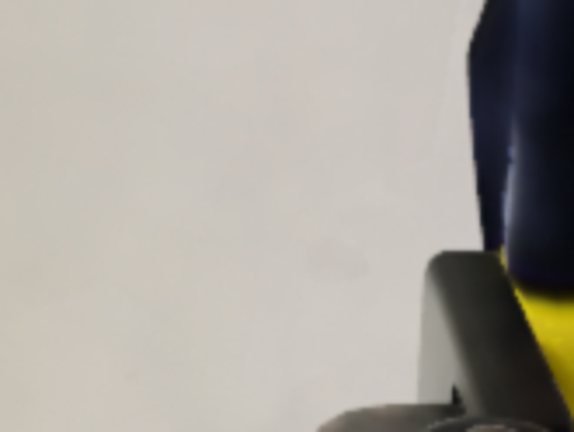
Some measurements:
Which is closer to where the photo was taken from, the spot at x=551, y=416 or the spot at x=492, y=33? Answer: spot at x=551, y=416
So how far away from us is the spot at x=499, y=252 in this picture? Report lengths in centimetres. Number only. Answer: 16.9
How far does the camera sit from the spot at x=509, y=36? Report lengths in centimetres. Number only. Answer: 16.6
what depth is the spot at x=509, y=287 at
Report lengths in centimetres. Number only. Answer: 15.7
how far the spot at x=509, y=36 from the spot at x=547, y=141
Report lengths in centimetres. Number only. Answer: 1.2
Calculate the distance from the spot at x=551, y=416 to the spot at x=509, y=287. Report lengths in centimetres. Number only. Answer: 2.4
